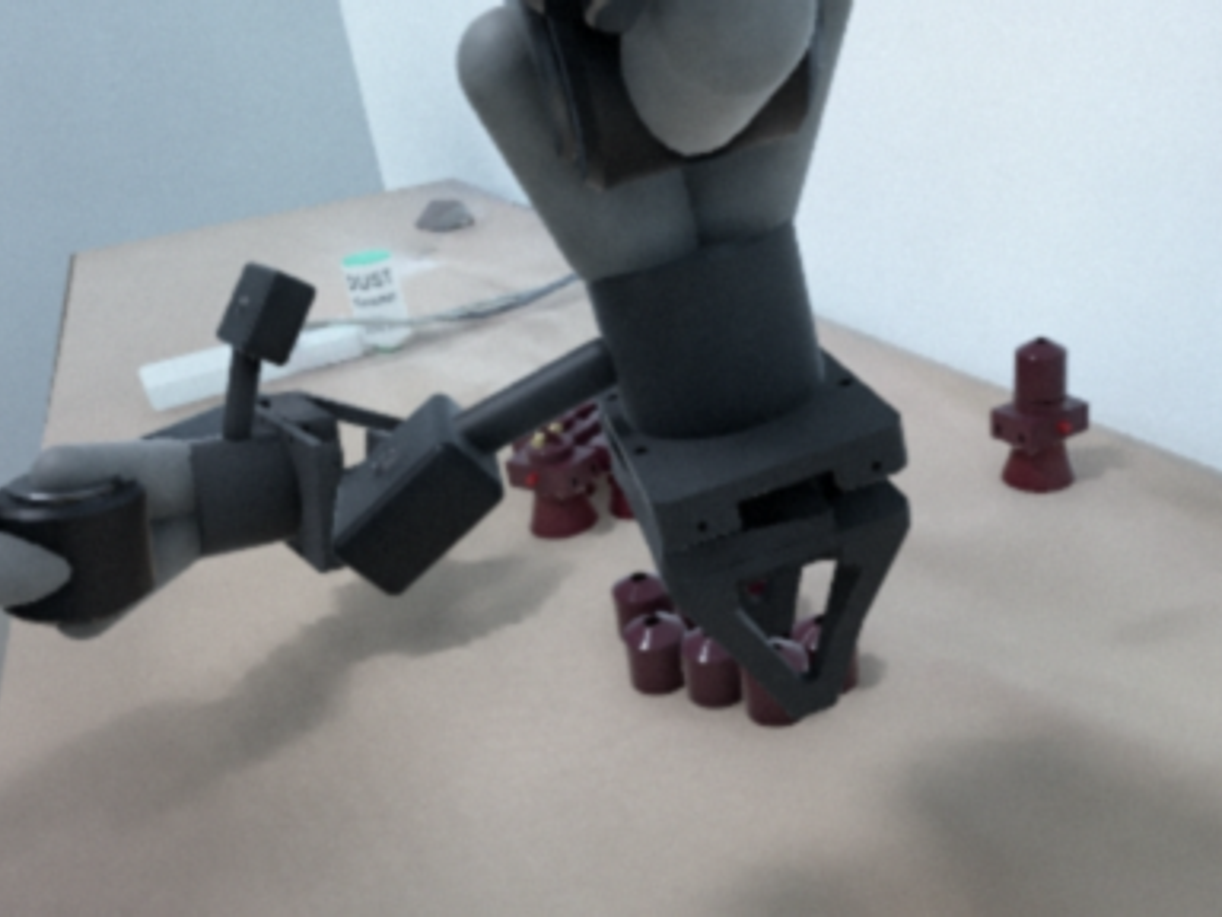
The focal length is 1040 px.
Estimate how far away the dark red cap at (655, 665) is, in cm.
48.2
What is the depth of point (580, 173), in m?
0.226
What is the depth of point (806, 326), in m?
0.269
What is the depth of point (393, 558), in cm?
26.1
